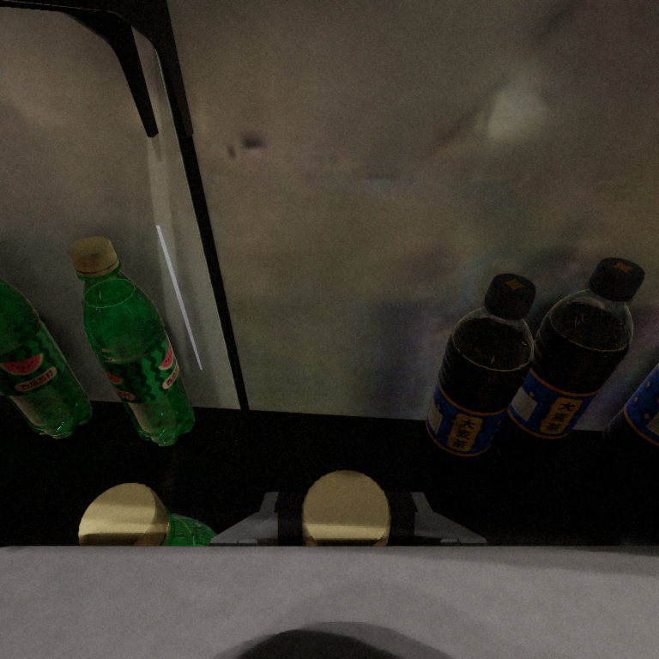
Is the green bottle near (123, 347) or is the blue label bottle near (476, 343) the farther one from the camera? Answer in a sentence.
The green bottle is the more distant one.
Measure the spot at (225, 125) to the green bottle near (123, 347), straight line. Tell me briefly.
Roughly 0.194 metres.
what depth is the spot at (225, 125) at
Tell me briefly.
Somewhere near 0.274 metres.
